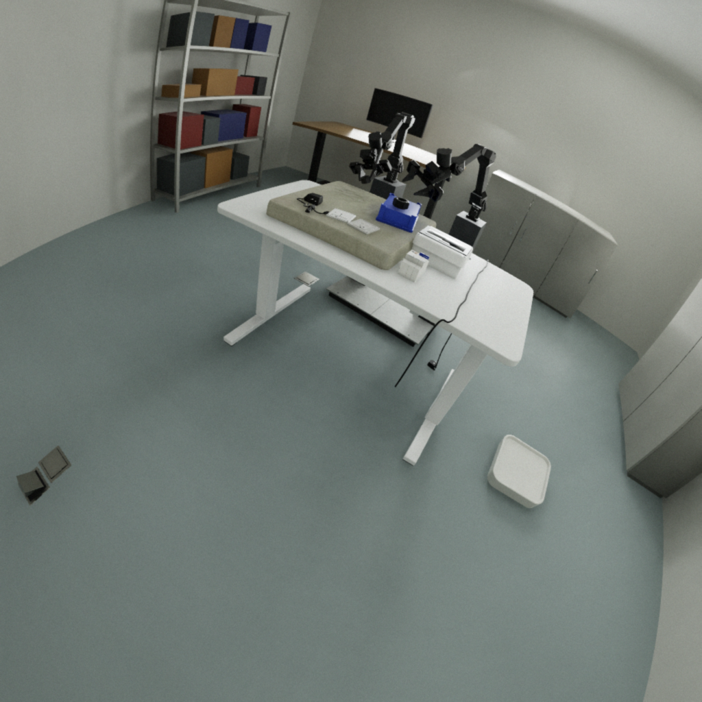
Relative to the camera, is pixel column 571, row 371 farther off than the white distribution box seen at column 439, row 245?
=> Yes
Is it the blue container seen at column 406, row 223 or pixel column 277, row 297 that's farther from the camera? Use a full sentence.
=> Of the blue container seen at column 406, row 223 and pixel column 277, row 297, the more distant from the viewpoint is pixel column 277, row 297.
How much distance lies between the blue container seen at column 406, row 223 and the white distribution box seen at column 439, row 245, point to point, in mm? Use a full sentence.
=> Between the blue container seen at column 406, row 223 and the white distribution box seen at column 439, row 245, the distance is 165 mm.
